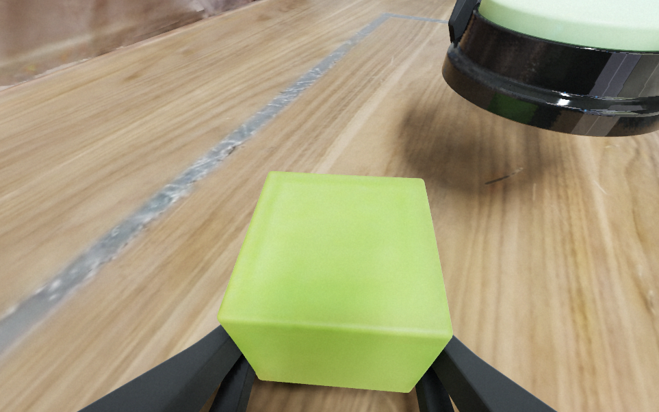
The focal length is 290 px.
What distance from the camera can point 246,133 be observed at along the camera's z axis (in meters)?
0.245

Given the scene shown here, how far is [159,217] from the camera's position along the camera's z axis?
181 millimetres

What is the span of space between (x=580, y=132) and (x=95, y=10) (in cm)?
46.8

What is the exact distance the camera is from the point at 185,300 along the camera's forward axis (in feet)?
0.468

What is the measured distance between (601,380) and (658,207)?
139 millimetres

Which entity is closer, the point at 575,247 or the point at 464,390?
the point at 464,390

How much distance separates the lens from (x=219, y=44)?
397 millimetres

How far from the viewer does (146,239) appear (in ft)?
0.554

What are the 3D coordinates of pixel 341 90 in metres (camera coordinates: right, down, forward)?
(0.012, -0.117, 0.300)

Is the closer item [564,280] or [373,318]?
[373,318]

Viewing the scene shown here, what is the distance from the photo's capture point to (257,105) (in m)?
0.280

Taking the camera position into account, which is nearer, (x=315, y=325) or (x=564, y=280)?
(x=315, y=325)

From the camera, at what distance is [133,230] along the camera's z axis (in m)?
0.173

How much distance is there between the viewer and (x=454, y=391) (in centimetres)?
6.7

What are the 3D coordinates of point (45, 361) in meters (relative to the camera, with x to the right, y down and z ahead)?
(-0.118, 0.065, 0.124)

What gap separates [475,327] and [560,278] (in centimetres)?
5.7

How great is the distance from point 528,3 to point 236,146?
195mm

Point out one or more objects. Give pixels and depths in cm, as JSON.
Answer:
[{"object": "green block", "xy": [357, 246], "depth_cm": 8.2}]
